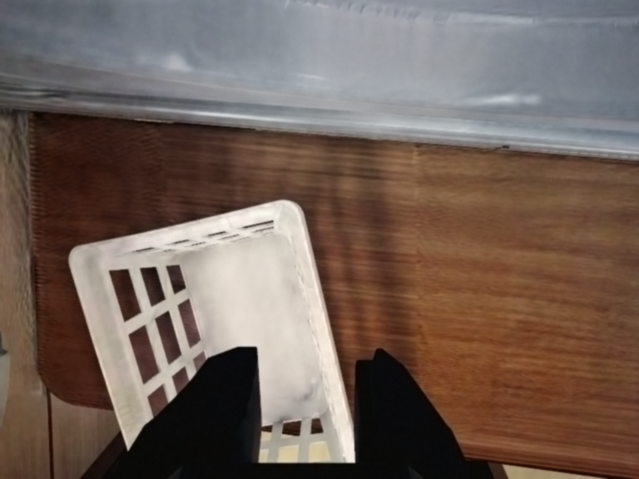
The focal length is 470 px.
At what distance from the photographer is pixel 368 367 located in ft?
0.361

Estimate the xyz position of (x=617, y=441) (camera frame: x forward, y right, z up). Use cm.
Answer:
(25.5, 16.2, -10.9)

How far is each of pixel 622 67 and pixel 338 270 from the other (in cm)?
15.3

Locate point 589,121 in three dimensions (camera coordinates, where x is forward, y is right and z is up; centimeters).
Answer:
(15.8, 9.0, 3.9)

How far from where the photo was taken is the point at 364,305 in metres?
0.253

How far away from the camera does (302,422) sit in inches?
10.37

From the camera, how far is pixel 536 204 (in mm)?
235

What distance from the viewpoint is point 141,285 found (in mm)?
224

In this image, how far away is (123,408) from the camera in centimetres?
20.9

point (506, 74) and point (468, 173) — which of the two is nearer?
point (506, 74)

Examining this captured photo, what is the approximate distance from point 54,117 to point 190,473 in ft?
0.822

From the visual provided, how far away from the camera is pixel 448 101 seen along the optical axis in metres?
0.151

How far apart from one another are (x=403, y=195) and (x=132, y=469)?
188 mm

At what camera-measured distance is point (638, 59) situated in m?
0.136

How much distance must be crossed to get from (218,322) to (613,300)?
8.16 inches

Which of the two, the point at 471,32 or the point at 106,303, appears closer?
the point at 471,32

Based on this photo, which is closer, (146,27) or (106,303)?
(146,27)
